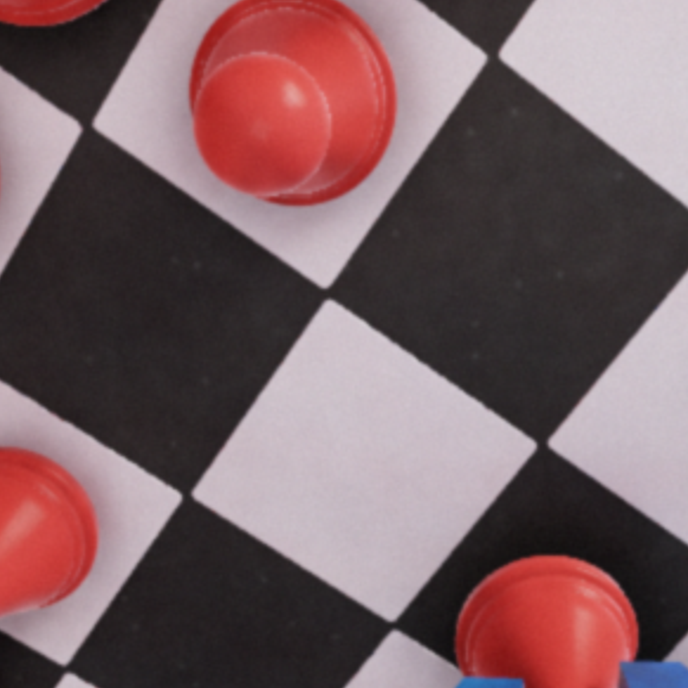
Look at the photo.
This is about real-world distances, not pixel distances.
The spot at (500, 414) and the spot at (100, 308): distance?
Answer:
About 3.3 cm
Need depth of the spot at (100, 195) from the camera.
Answer:
About 9.3 cm
What's the distance from my viewpoint to the spot at (500, 414)?
Answer:
About 9.5 cm
From this vantage point, how far off is the spot at (367, 462)?
Answer:
About 9.7 cm
what is distance of the spot at (291, 410) to the camera
Answer:
About 9.6 cm
Looking at this photo, what's the depth of the spot at (100, 308)?
Answer:
About 9.5 cm
Camera-to-spot at (133, 242) range?
Answer:
About 9.4 cm
